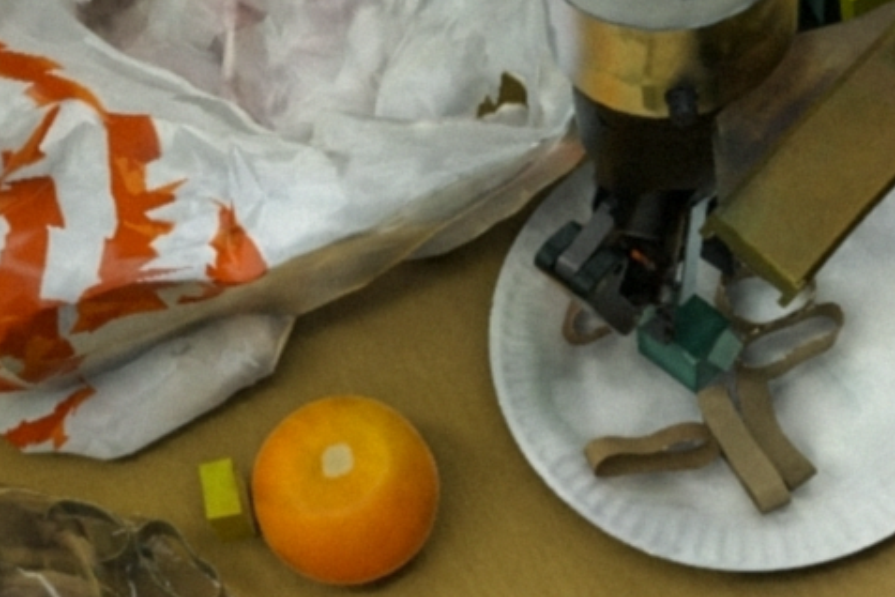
the wide rubber band @ (712,398) camera distance:
895 mm
the orange toy @ (361,464) width estimate:
76 mm
the orange toy @ (361,464) distance to camera:
854 mm
